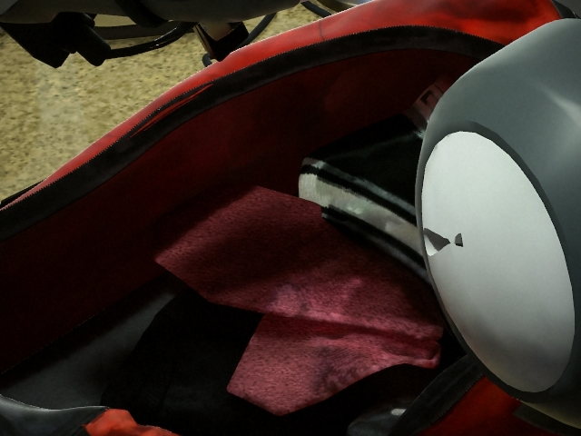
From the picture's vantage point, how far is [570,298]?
1.768ft

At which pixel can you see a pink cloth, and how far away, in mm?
[341,307], 1380 mm

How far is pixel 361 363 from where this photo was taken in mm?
1347

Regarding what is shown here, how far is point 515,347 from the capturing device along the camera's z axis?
55.8 cm

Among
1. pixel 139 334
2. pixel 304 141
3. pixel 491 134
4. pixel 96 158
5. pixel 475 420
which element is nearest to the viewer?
pixel 491 134

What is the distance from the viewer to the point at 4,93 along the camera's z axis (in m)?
1.708

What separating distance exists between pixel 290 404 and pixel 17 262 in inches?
7.96

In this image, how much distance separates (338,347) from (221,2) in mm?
639

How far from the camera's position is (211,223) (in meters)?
1.479

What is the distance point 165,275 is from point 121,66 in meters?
0.264

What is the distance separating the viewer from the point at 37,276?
1.444m

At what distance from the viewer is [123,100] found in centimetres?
168.7

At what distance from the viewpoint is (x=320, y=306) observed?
138.1 centimetres

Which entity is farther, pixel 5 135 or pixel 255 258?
pixel 5 135

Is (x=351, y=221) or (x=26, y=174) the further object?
(x=26, y=174)

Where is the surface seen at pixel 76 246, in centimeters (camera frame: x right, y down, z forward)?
(-13.6, 1.8, 145.5)

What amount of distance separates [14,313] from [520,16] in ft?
1.230

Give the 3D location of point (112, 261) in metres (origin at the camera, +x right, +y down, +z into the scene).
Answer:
(-0.116, 0.028, 1.488)
